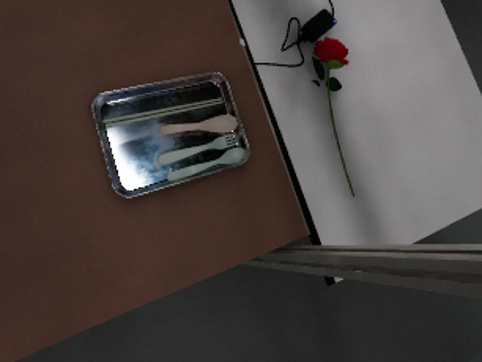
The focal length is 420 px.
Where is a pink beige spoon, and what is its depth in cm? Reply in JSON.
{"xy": [230, 125], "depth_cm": 84.0}
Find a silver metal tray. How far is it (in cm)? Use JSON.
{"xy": [123, 155], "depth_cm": 76.0}
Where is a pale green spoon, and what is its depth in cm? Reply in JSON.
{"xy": [178, 173], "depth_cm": 78.4}
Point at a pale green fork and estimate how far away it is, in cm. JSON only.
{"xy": [170, 158], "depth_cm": 78.6}
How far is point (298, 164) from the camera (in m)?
0.887
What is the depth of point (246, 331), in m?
1.436
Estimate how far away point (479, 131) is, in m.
1.104
